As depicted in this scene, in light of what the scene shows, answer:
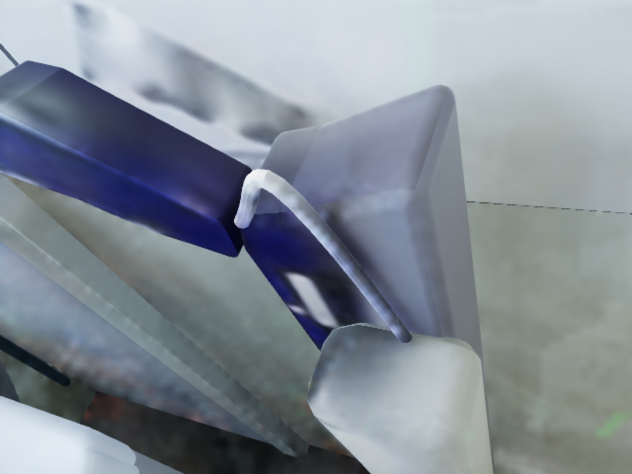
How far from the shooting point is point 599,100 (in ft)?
0.642

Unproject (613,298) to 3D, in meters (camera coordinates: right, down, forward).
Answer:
(0.170, 0.035, 0.301)

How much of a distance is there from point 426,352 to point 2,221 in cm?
38.0

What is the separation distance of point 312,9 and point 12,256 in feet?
1.588

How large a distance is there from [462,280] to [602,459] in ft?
1.443

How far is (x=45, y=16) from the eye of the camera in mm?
255

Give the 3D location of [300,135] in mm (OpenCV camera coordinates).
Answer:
(-6, -43, 223)

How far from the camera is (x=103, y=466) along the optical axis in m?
0.181

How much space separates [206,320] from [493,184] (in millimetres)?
412

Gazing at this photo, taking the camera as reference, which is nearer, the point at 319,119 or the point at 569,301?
the point at 319,119

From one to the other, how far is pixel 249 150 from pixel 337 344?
0.118 meters

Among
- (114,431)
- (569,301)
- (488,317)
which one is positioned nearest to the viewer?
(569,301)

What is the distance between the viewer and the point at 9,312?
0.820 metres

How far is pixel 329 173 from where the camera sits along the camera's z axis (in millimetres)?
191

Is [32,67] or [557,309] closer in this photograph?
[32,67]

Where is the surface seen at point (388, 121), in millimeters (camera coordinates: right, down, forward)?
(26, -41, 187)

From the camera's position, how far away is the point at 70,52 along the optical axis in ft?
0.893

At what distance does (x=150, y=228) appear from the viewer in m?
0.230

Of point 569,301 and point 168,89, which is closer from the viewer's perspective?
point 168,89

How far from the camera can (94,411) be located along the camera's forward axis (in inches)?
50.55

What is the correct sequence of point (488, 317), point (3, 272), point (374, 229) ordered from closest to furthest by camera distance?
point (374, 229)
point (488, 317)
point (3, 272)

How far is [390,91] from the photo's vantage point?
0.225m

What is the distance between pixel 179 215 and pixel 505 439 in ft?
1.753
